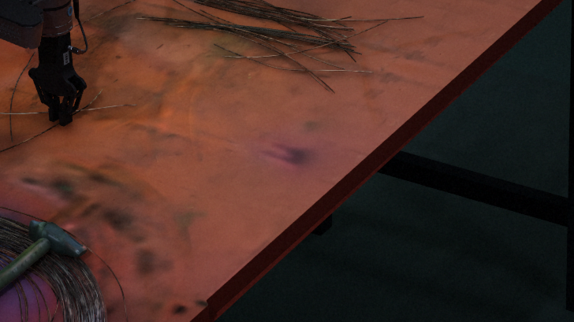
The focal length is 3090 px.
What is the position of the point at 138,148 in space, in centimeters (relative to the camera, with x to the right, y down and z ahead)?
(-20.4, -1.7, 424.6)

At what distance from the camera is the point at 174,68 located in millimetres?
4437

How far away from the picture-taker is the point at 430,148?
5.685 meters

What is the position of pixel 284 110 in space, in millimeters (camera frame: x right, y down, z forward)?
(-4, -71, 4323)

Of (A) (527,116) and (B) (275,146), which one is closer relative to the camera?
(B) (275,146)

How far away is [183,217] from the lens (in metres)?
4.088

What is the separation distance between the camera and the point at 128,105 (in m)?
4.347

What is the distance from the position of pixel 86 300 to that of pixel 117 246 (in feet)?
0.440

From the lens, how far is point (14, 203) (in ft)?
13.555

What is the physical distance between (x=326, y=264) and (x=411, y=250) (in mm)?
154

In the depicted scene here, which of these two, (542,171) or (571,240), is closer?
(571,240)

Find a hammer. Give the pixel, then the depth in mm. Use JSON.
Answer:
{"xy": [59, 241], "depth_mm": 3996}

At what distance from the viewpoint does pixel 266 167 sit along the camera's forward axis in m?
4.193

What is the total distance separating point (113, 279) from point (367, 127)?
1.629 ft

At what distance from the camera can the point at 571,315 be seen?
17.064ft

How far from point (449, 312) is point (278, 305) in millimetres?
290

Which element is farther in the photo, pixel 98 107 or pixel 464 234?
pixel 464 234

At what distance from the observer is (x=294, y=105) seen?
4.335 m
